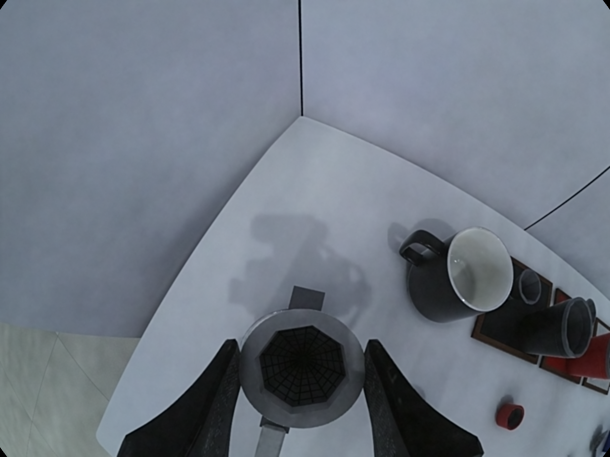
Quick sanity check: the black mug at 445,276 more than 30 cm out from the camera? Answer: No
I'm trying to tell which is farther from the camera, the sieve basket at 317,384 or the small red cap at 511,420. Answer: small red cap
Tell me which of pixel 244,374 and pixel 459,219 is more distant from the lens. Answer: pixel 459,219
